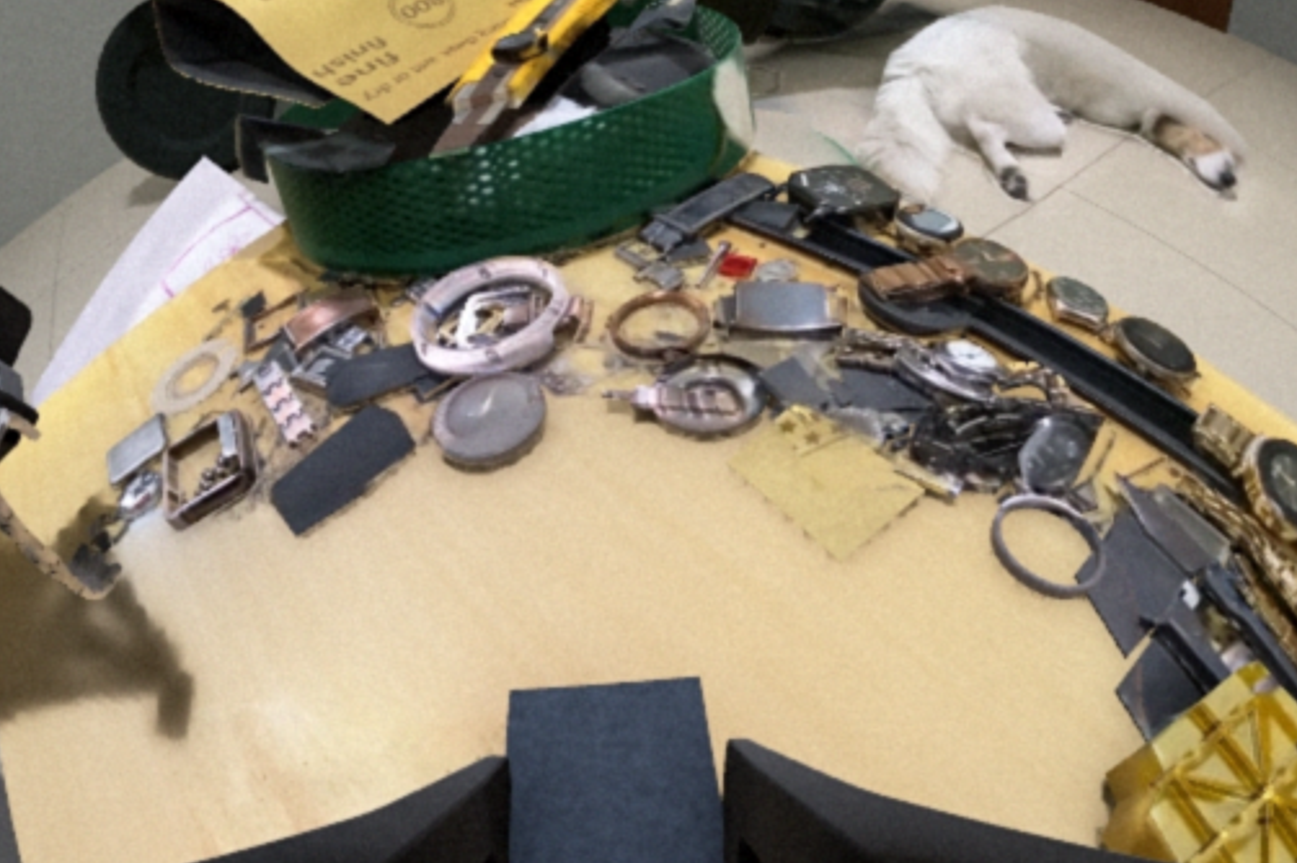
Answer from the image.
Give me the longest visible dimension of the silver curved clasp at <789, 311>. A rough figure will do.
2in.

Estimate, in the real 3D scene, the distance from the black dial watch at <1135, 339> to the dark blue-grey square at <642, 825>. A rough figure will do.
10in.

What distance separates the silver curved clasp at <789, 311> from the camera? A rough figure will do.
9in.

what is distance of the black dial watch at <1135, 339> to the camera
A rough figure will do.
8in.

